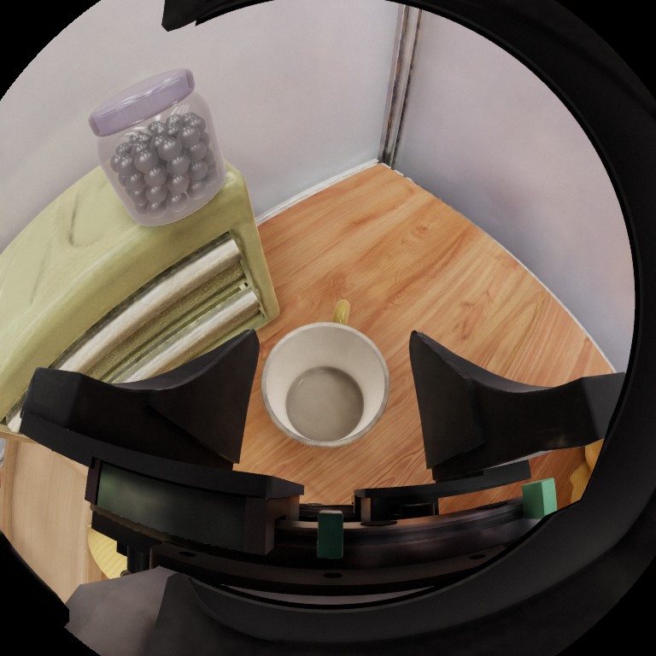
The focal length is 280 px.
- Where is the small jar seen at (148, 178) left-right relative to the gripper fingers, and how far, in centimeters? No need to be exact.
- Left by 8 cm.
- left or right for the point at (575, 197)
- Right.
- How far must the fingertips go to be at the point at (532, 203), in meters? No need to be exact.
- 0.40 m.
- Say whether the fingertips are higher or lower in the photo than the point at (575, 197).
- Lower.
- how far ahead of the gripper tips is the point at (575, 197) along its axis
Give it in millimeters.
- 214 mm.
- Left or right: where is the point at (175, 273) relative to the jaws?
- Left.
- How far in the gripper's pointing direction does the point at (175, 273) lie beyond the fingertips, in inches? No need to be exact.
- 1 in.
